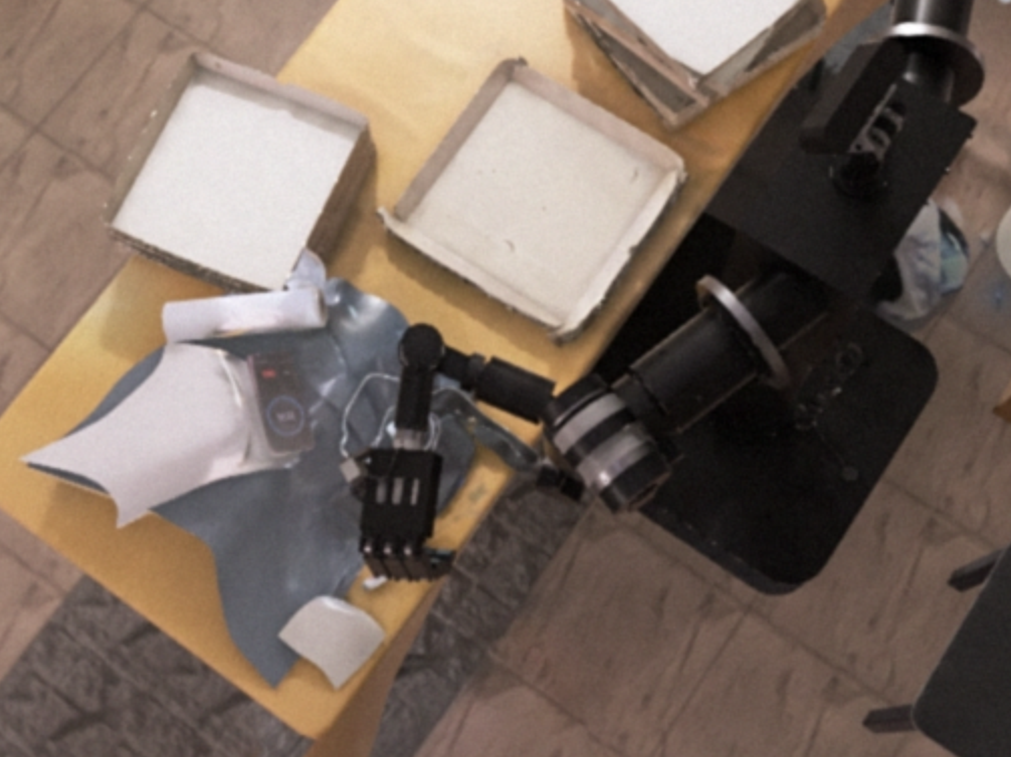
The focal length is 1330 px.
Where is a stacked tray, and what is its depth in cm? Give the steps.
Pixel: (256, 137)
Edges: (144, 126), (327, 213)
Apparent span = √((327 − 144)² + (213 − 126)²) = 203 px
True span ≈ 35.7 cm
Depth = focal length × true span ÷ apparent span = 1330 × 35.7 ÷ 203 = 233.9 cm
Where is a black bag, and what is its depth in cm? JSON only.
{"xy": [457, 446], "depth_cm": 217.1}
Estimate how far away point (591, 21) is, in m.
2.30
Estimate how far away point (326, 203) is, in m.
2.20
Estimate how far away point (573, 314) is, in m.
2.24
